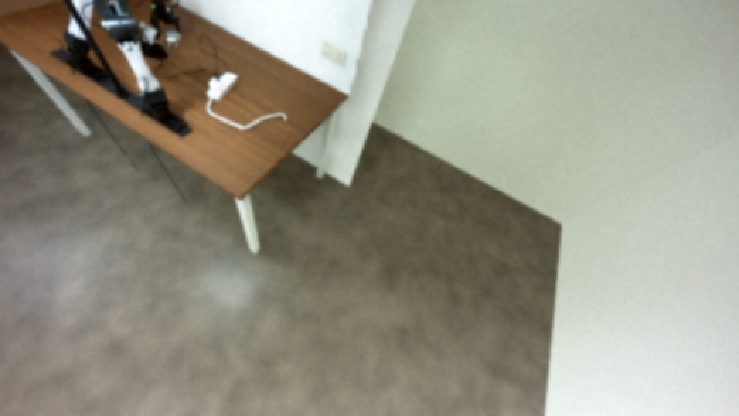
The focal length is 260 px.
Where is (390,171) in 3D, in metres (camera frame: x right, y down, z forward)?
(0.149, -0.308, 2.315)

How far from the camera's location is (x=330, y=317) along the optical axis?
157.9cm

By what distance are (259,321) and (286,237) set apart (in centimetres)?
54.4

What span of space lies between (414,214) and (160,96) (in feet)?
5.742

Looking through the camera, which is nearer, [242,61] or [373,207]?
[242,61]

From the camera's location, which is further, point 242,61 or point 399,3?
point 242,61

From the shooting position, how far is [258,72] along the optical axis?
140.1cm

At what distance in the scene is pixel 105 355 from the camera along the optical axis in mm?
1166

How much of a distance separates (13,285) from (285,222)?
1460mm

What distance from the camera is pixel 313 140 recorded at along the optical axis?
1914 mm

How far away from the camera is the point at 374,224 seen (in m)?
2.000

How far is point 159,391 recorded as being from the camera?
1173 mm

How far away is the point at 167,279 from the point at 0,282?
80.9cm

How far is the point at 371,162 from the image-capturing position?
91.24 inches

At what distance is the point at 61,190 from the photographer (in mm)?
1460

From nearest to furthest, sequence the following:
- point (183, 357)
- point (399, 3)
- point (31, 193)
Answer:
point (399, 3), point (183, 357), point (31, 193)

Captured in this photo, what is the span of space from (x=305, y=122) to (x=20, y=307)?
1746 mm

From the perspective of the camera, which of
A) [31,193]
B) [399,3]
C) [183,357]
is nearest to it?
[399,3]

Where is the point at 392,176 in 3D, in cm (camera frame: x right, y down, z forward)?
(17.2, -26.9, 229.9)

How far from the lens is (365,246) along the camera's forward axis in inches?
74.19

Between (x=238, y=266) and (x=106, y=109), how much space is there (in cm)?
102.9

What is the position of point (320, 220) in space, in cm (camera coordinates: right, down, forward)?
(-37.4, 9.1, 188.9)

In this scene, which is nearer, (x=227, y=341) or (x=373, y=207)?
(x=227, y=341)
